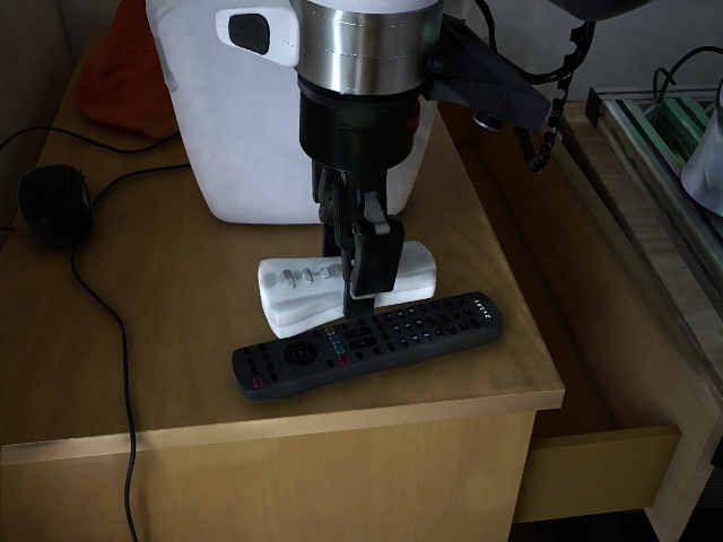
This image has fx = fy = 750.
**Question:** Work out how far pixel (346, 258) is from the camera's viewpoint. Round it.
**Answer:** 50 centimeters

**Question:** Does pixel (8, 194) appear deeper in the image than the black remote control @ (281, 368)? Return a boolean.
**Answer:** true

**Question:** How far is the white remote control @ (293, 293) from me, looking through this camera? Round it.
**Answer:** 53 centimeters

**Question:** how far apart pixel (608, 294) and the waste bin bag @ (162, 7)
Round it.
**Answer:** 53 centimeters

**Question:** How much further from the lens than the waste bin bag @ (162, 7) is pixel (34, 15)? Round it.
**Answer:** 46 centimeters

**Question:** So how far away from us is pixel (543, 304) in this picture? Round it.
**Answer:** 97 centimeters

